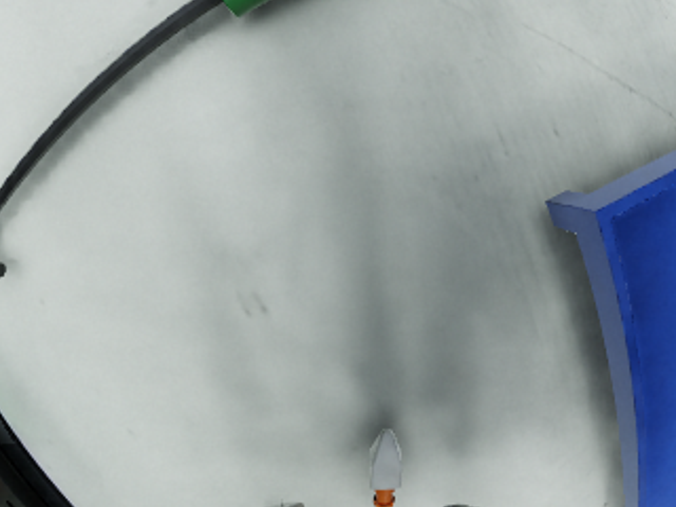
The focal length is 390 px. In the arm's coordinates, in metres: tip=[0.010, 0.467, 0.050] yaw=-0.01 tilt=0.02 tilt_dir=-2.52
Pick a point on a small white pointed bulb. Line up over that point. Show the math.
Small white pointed bulb: pixel (379, 470)
Spot straight below the gripper: (377, 446)
Offset right in the picture ≈ 0.001 m
Offset up in the picture ≈ -0.006 m
Picture right, in the arm's axes = (cos(yaw), sin(yaw)) = (cos(-0.01), sin(-0.01)) = (1.000, -0.010)
Picture up, in the arm's axes = (-sin(yaw), cos(yaw)) = (0.010, 1.000)
Move = offset right · picture right + offset up · picture up = 0.001 · (1.000, -0.010) + (-0.006) · (0.010, 1.000) = (0.001, -0.006) m
Goal = tip + move = (0.010, 0.467) + (0.001, -0.006) = (0.011, 0.461) m
Distance to move = √(0.001² + (-0.006)²) = 0.006 m
Lined up already (within 0.02 m)? 0.006 < 0.02, so yes
